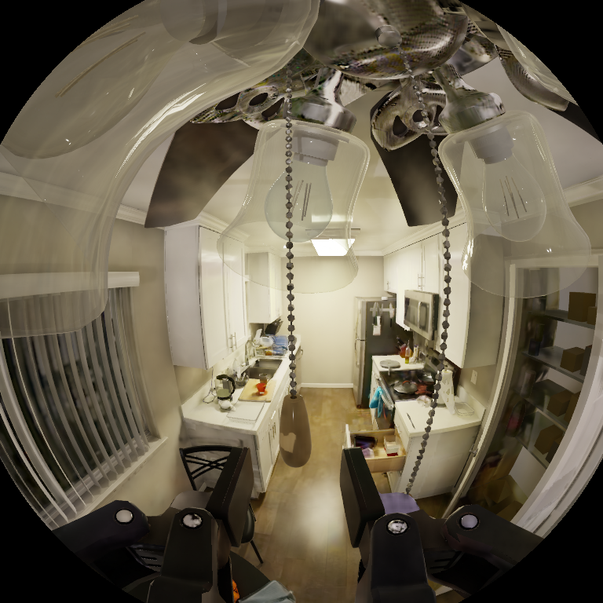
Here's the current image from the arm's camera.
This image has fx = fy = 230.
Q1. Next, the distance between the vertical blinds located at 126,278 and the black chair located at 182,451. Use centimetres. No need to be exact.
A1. 117 cm

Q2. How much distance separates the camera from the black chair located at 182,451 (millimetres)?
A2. 1221 mm

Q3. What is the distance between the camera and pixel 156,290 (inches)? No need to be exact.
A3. 55 in

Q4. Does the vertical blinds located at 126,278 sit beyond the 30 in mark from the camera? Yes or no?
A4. Yes

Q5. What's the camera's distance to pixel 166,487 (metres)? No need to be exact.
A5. 1.15 m

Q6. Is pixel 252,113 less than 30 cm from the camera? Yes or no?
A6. Yes

